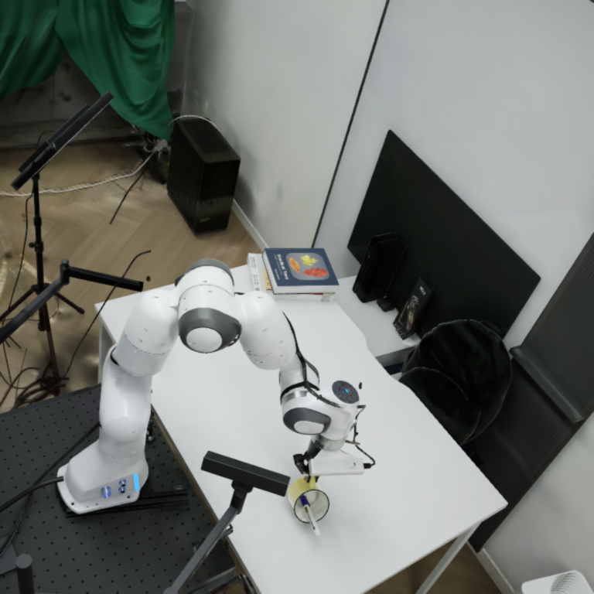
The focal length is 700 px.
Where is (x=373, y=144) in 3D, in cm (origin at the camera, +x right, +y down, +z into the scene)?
(30.5, -61.1, 280.6)

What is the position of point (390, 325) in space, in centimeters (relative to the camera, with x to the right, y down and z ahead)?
(37.7, 11.3, 281.0)

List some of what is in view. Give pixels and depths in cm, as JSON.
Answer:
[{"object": "dark blue book", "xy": [317, 273], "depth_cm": 253.8}, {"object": "white book", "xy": [257, 261], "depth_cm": 258.6}]

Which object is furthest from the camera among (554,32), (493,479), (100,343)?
(493,479)

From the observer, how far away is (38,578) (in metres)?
1.607

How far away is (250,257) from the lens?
259.1 centimetres

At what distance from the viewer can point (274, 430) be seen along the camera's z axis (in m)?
2.094

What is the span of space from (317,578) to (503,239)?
4.014ft

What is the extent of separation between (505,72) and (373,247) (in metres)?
0.818

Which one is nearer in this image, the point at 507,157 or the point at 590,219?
the point at 590,219

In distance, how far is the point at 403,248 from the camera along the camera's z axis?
2.719 metres

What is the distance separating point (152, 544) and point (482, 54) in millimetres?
1751

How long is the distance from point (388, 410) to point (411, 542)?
1.474 feet

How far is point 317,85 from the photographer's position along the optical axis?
3083 mm

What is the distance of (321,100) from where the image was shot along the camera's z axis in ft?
10.108

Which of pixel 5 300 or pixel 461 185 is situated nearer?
pixel 461 185

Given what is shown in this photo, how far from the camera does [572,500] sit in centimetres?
229.4

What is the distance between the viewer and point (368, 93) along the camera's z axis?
9.082ft
